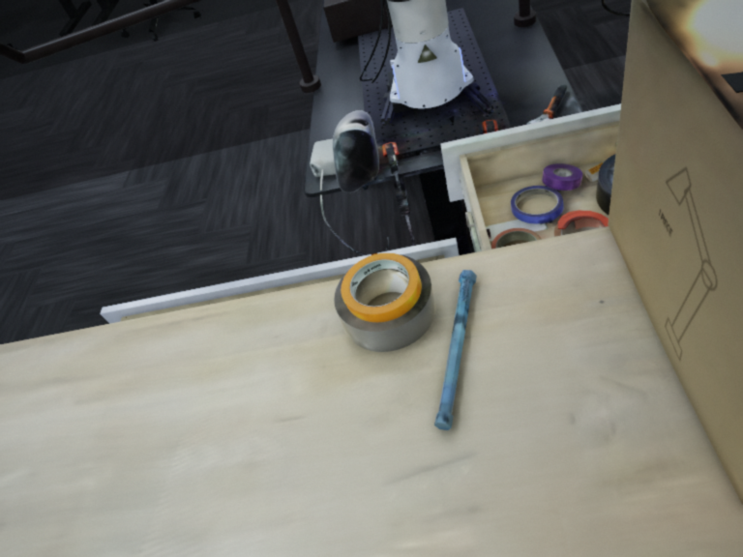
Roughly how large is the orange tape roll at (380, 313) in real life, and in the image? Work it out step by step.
Real size ~ 10.2 cm
Edge pixels: (346, 305), (416, 270)
Size in pixels = sqrt((416 - 346)**2 + (305 - 270)**2) = 78 px
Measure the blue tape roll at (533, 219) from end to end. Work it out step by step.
Real size ~ 9.5 cm
Edge pixels: (510, 205), (564, 205)
Size in pixels = 564 - 510 = 54 px
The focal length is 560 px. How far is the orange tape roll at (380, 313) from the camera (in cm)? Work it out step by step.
Distance from the camera = focal length * real size / size in pixels = 560 * 10.2 / 78 = 73.2 cm
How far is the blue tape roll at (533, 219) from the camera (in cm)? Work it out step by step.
Distance from the camera = focal length * real size / size in pixels = 560 * 9.5 / 54 = 98.5 cm
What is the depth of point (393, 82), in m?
1.279
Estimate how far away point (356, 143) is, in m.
1.096
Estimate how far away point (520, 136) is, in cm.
105.9
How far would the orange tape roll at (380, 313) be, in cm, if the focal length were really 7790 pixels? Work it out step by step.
Distance from the camera = focal length * real size / size in pixels = 7790 * 10.2 / 78 = 1018.7 cm
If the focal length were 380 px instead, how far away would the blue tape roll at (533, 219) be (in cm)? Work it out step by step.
Distance from the camera = focal length * real size / size in pixels = 380 * 9.5 / 54 = 66.9 cm
